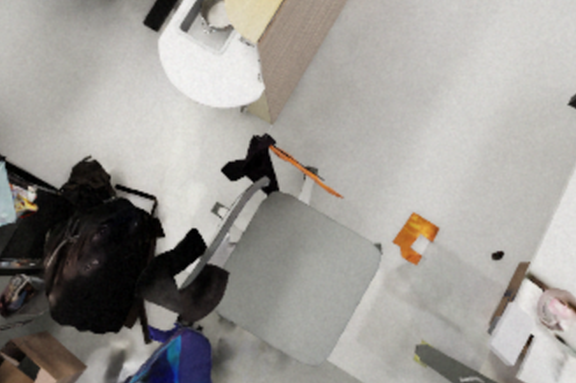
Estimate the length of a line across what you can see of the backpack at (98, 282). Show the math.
Actual size ≈ 49.9 cm
Edges: (93, 333), (109, 198)
Size in pixels = √((109 - 93)² + (333 - 198)²) = 136 px
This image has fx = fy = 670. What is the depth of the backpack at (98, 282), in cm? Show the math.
Depth = focal length × actual size / size in pixels = 670 × 49.9 / 136 = 245.8 cm
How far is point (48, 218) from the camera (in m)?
2.449
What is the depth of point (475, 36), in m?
2.799
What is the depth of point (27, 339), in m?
2.391
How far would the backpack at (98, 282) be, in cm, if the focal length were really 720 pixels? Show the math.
Depth = focal length × actual size / size in pixels = 720 × 49.9 / 136 = 264.2 cm
